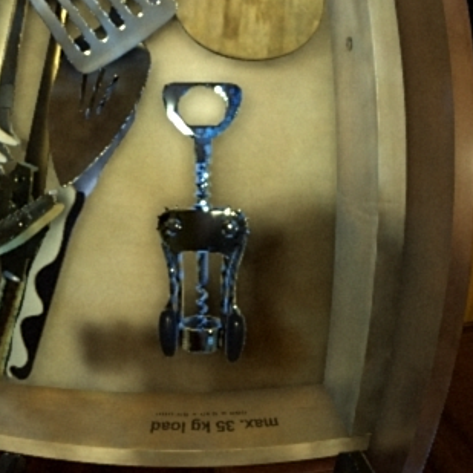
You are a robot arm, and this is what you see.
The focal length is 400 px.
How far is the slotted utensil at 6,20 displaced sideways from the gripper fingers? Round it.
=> 11 centimeters to the left
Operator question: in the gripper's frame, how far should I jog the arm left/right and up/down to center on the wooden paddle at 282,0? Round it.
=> 7 centimeters to the right, 19 centimeters up
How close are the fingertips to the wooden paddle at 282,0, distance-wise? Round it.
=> 26 centimeters
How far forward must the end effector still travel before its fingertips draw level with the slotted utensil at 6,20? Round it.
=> 14 centimeters
